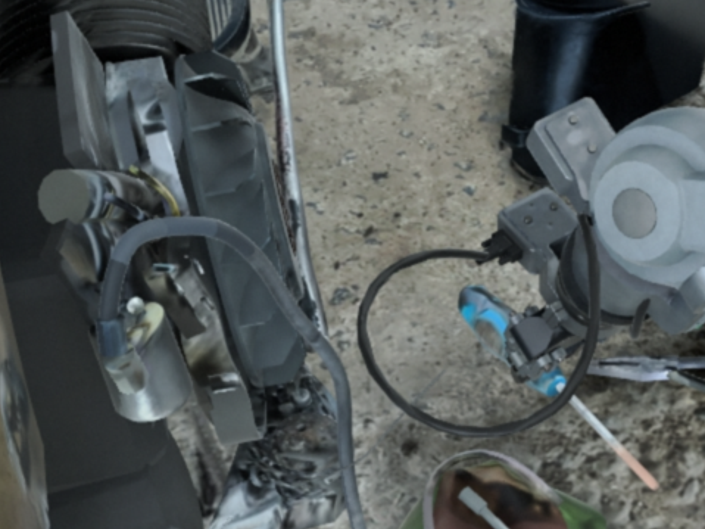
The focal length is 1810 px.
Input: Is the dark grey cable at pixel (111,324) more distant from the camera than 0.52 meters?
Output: Yes
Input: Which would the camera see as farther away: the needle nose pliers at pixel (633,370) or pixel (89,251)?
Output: The needle nose pliers at pixel (633,370)
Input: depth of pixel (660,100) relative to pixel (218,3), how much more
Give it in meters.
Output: 0.32 meters
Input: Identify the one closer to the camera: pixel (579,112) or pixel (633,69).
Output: Pixel (579,112)
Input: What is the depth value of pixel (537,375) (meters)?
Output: 1.13 meters
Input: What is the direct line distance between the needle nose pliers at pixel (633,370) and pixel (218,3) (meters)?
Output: 0.44 meters
